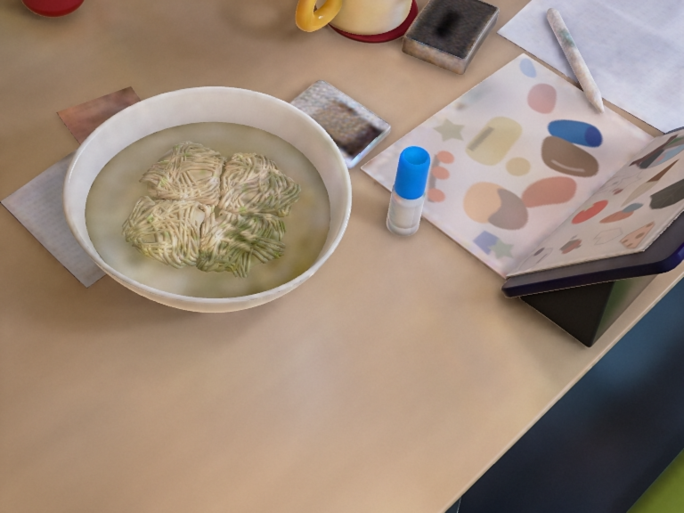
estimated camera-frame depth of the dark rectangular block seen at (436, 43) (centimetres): 111.6
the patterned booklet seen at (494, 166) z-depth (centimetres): 104.9
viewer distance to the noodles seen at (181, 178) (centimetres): 90.9
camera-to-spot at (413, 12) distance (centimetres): 116.1
